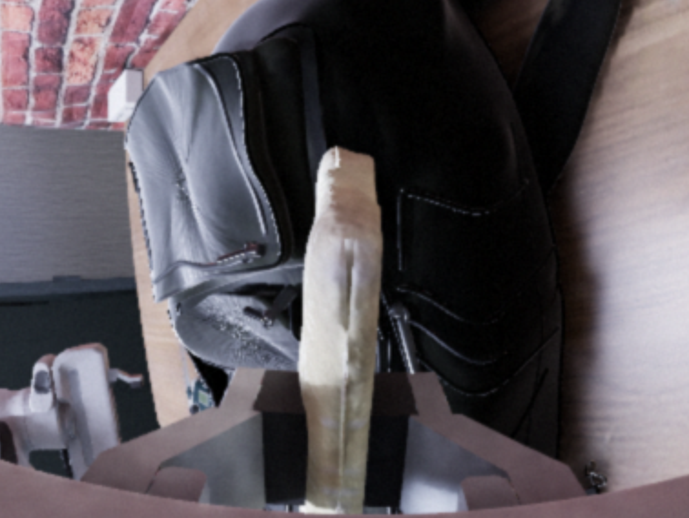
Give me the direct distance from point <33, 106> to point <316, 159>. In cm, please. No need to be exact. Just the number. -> 101
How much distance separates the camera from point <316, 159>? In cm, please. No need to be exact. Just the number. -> 26
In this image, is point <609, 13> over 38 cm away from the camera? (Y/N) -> N
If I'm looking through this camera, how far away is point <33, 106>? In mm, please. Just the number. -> 977
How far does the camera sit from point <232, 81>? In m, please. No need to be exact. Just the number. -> 0.25
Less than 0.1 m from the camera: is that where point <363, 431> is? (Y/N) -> Y
